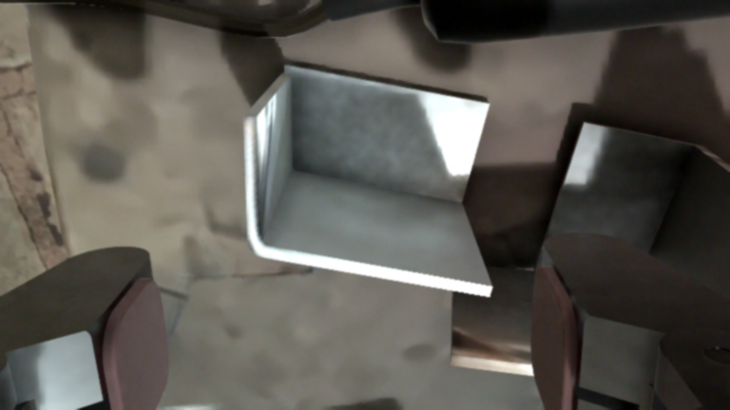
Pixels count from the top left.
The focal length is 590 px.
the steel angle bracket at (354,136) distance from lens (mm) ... 225
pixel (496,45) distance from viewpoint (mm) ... 214
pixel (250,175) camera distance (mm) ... 160
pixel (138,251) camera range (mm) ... 147
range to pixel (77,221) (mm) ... 244
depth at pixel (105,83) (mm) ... 222
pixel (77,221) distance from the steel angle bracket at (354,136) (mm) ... 121
